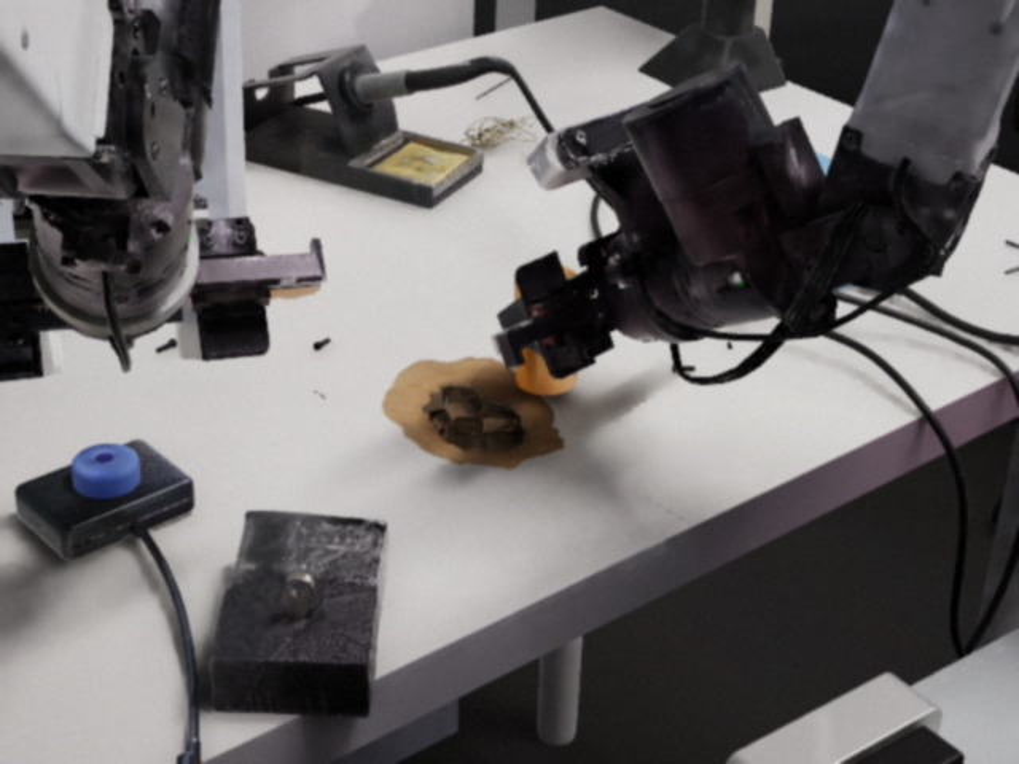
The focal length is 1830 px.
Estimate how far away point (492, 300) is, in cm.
108.8
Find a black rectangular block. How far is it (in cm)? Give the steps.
Pixel: (304, 669)
Endpoints: (220, 608), (378, 622)
Apparent size = sqrt((378 - 220)^2 + (622 - 608)^2) = 159 px
True size: about 6.8 cm
Depth = focal length * true size / apparent size = 1830 * 6.8 / 159 = 78.3 cm
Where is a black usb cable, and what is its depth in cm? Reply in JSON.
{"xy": [195, 753], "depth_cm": 72.9}
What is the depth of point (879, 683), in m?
0.596
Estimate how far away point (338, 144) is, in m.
1.217
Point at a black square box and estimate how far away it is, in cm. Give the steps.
Pixel: (80, 518)
Endpoints: (32, 528), (182, 471)
Apparent size = sqrt((182 - 32)^2 + (528 - 471)^2) = 160 px
True size: about 7.5 cm
Depth = focal length * true size / apparent size = 1830 * 7.5 / 160 = 85.8 cm
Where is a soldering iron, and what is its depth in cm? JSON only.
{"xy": [366, 86], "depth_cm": 119.9}
